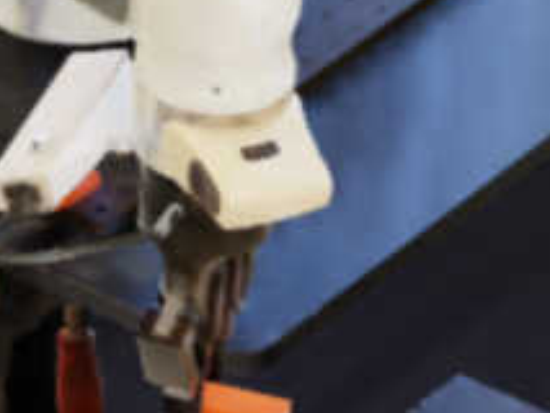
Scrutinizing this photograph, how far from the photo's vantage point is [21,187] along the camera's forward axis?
2764 millimetres

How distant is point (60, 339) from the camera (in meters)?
3.247

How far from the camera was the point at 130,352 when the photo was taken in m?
4.597

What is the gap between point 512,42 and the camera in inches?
131.11

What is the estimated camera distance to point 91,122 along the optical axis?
2808 mm

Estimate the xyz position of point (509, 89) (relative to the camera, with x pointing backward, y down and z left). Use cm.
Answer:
(-328.5, -7.5, -14.9)

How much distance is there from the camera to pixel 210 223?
9.162 feet

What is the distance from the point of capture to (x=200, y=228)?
2.795m

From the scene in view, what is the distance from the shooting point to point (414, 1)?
335.5 cm

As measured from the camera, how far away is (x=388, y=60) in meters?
3.319

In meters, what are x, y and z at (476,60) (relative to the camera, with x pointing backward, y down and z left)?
(-3.314, -0.094, -0.129)

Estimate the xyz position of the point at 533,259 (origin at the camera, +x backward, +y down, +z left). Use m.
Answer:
(-4.694, 0.048, -0.235)
